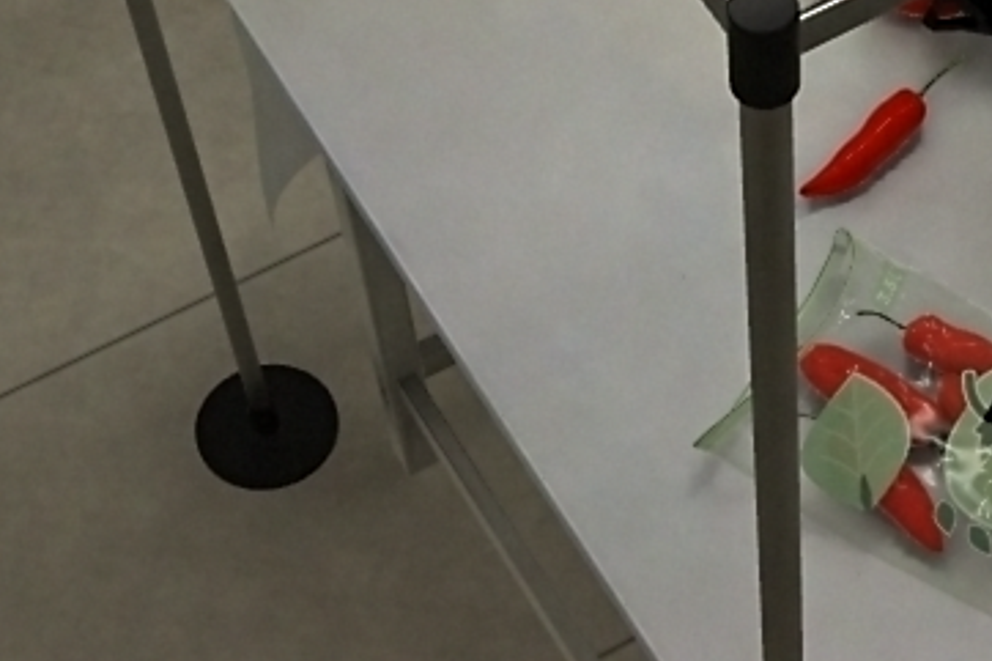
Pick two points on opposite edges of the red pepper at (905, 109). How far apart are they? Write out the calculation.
True size ≈ 16.8 cm
Endpoints: (819, 197), (961, 54)
Apparent size = √((961 - 819)² + (197 - 54)²) = 202 px
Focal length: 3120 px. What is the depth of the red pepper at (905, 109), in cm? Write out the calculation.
Depth = focal length · true size / apparent size = 3120 · 16.8 / 202 = 259.5 cm
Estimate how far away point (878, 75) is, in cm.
259.6
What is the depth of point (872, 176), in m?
2.543
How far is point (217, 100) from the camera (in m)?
3.505
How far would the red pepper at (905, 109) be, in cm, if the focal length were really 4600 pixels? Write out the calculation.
Depth = focal length · true size / apparent size = 4600 · 16.8 / 202 = 382.6 cm
